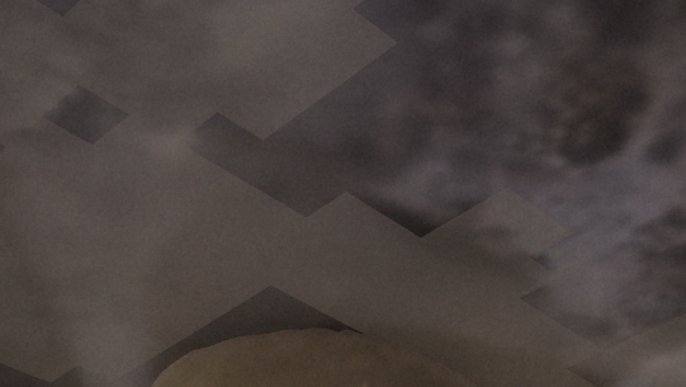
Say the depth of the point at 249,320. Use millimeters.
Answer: about 110mm
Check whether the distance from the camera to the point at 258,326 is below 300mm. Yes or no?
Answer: yes
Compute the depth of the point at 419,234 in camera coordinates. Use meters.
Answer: about 0.100m
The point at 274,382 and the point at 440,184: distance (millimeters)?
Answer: about 22mm
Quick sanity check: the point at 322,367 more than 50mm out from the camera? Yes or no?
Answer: yes
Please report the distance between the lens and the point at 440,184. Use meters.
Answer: about 0.095m
